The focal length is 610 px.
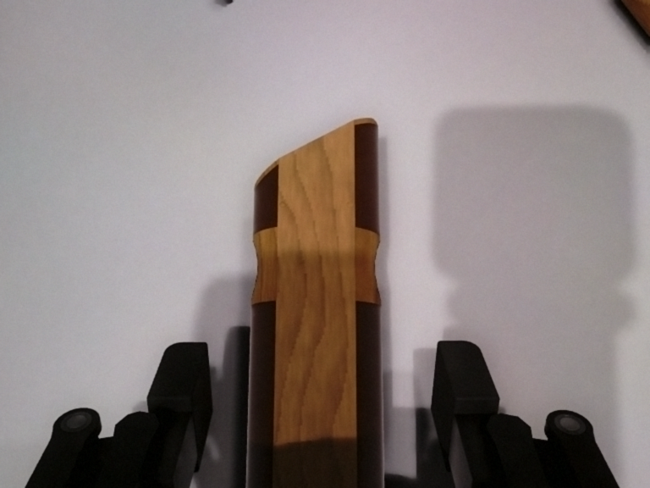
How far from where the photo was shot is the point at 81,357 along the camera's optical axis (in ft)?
0.52

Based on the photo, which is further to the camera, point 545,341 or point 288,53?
point 288,53

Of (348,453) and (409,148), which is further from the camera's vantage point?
(409,148)

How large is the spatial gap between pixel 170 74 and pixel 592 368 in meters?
0.14

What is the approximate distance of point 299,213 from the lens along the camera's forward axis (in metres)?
0.13

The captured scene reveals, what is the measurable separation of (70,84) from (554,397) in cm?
15.5

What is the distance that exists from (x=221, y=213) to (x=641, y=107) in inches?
4.55

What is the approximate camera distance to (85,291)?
162mm

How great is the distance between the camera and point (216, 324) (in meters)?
0.16

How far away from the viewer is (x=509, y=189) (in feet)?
0.53

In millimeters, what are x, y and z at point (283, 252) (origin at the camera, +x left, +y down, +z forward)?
(9, 2, 132)

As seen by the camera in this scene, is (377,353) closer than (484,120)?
Yes

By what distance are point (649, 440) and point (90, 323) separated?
141 mm

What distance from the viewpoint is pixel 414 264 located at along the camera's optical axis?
158 millimetres

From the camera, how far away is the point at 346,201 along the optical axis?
134 mm

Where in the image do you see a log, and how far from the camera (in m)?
(305, 268), 0.131 m

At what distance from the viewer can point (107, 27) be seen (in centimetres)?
17.8

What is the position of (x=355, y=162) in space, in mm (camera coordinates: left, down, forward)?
(-7, -18, 136)
